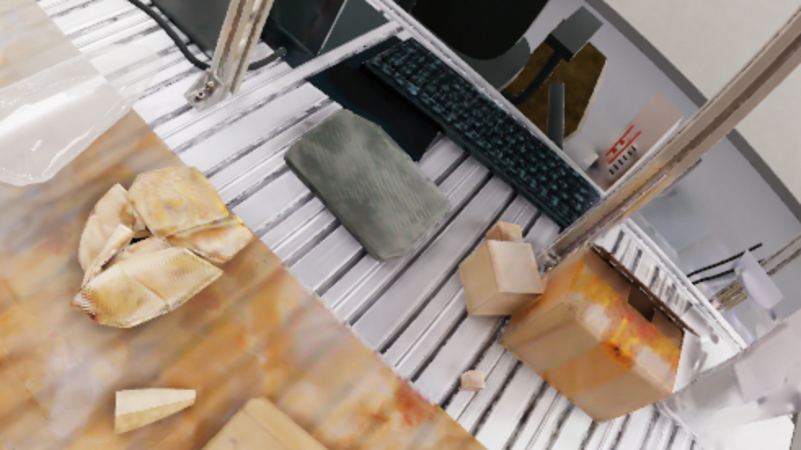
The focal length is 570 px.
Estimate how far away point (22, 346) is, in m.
0.396
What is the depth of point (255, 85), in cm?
65.6
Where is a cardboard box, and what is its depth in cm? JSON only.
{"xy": [604, 341], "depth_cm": 46.9}
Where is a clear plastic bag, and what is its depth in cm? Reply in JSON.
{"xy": [7, 150], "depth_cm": 45.9}
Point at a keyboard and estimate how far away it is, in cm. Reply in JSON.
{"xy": [557, 199], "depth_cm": 69.1}
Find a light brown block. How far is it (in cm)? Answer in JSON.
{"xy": [495, 263], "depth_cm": 54.1}
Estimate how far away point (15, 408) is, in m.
0.366
